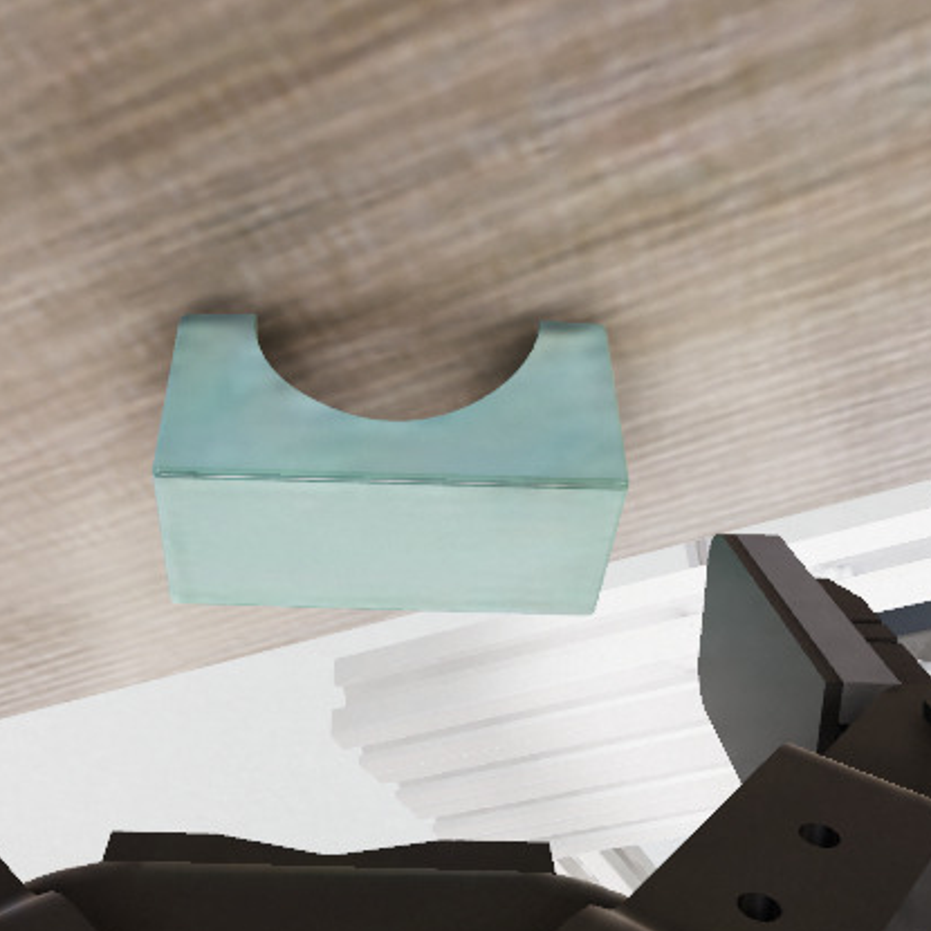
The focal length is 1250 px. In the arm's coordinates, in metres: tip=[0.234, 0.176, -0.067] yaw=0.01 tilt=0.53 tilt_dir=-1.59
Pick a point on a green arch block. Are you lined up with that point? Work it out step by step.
Green arch block: at (443, 483)
Going straight down, the gripper lands at: (347, 510)
Offset right in the image ≈ 0.012 m
Offset up in the image ≈ 0.007 m
Image right, in the arm's axes = (cos(yaw), sin(yaw)) = (cos(0.01), sin(0.01)) = (1.000, 0.010)
Image up, in the arm's axes = (-sin(yaw), cos(yaw)) = (-0.010, 1.000)
Move = offset right × image right + offset up × image up = 0.012 × (1.000, 0.010) + 0.007 × (-0.010, 1.000) = (0.012, 0.007) m
New position = tip + move = (0.234, 0.176) + (0.012, 0.007) = (0.246, 0.183) m
Distance to move = √(0.012² + 0.007²) = 0.014 m
Lined up (within 0.02 m)? 0.014 < 0.02, so yes
